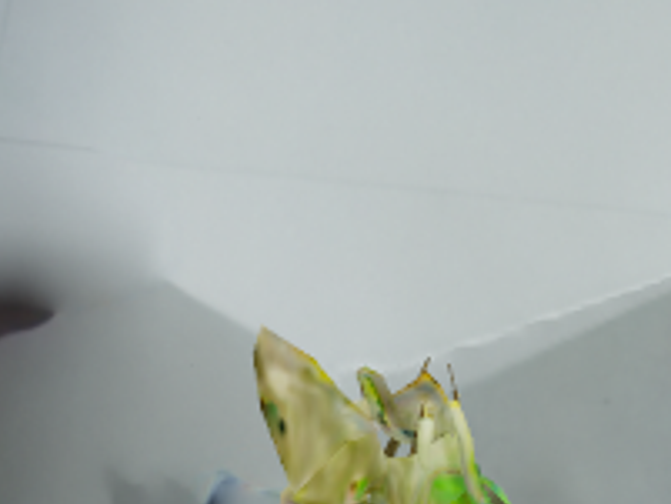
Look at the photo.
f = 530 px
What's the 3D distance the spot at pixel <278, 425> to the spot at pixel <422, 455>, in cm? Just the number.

4.2

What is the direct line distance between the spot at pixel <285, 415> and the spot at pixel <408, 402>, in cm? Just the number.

3.5

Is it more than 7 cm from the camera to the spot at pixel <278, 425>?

yes

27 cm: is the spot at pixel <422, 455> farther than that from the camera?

no

